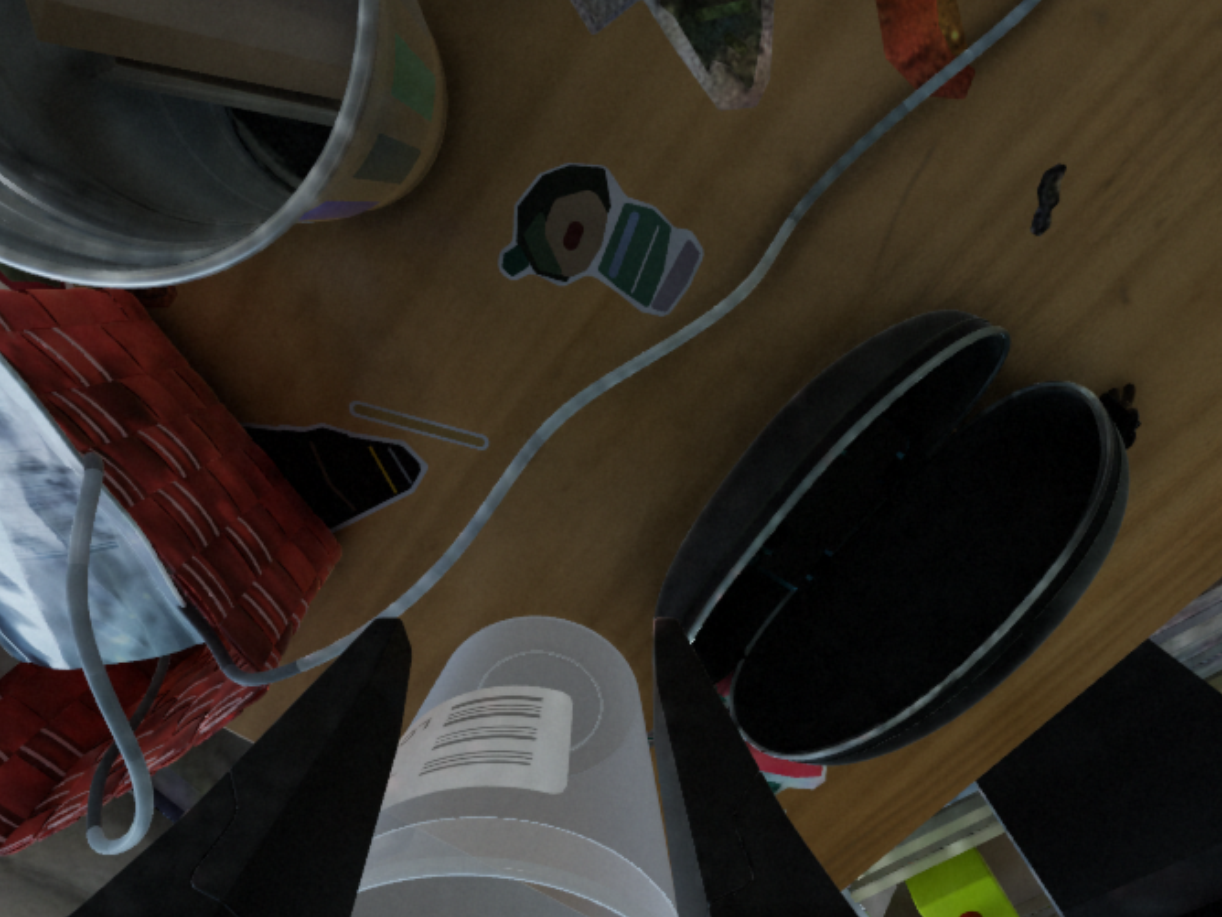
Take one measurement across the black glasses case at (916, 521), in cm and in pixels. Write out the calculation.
True size ≈ 15.9 cm
Endpoints: (730, 708), (1057, 380)
Size in pixels = sqrt((1057 - 730)^2 + (708 - 380)^2) = 463 px
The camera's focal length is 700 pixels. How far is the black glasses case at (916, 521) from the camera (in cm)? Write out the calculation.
Distance = focal length * true size / size in pixels = 700 * 15.9 / 463 = 24.0 cm
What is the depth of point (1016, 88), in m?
0.213
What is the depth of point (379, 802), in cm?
11.3
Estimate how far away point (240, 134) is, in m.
0.213
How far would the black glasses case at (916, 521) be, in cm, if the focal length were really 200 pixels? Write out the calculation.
Distance = focal length * true size / size in pixels = 200 * 15.9 / 463 = 6.9 cm
